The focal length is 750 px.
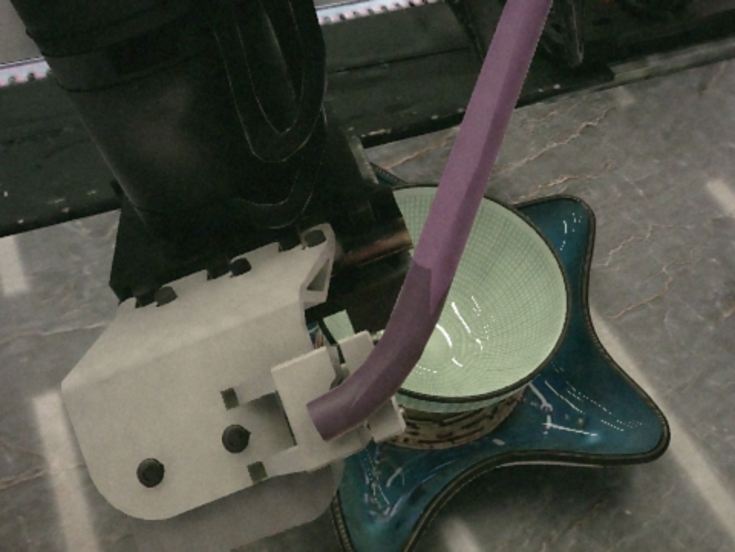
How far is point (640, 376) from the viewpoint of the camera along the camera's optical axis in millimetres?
378

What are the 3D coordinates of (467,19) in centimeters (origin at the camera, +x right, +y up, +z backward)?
(5.0, 12.7, -36.8)

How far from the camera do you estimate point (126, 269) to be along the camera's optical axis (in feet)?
0.680

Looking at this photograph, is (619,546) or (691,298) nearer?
(619,546)

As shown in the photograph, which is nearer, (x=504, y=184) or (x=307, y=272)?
(x=307, y=272)

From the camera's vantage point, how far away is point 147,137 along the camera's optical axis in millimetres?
187

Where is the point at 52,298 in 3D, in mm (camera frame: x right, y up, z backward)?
(-158, -11, -383)

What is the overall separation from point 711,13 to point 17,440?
0.516m

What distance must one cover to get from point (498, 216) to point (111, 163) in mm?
200

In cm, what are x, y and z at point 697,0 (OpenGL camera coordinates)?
(23.3, 19.5, -51.8)

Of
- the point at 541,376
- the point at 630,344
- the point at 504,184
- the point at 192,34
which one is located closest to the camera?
the point at 192,34

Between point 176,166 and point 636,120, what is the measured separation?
1.269ft

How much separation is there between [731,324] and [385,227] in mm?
286

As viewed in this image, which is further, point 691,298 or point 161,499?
point 691,298

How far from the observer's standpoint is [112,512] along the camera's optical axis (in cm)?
32.2

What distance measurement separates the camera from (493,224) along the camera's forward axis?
35.7 centimetres

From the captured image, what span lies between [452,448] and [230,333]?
8.20 inches

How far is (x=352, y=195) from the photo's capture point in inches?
7.88

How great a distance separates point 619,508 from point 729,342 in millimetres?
121

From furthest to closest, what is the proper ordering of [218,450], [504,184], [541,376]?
[504,184] → [541,376] → [218,450]

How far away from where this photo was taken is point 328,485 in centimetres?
15.0

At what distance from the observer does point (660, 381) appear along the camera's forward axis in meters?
0.377

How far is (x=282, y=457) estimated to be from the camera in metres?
0.138
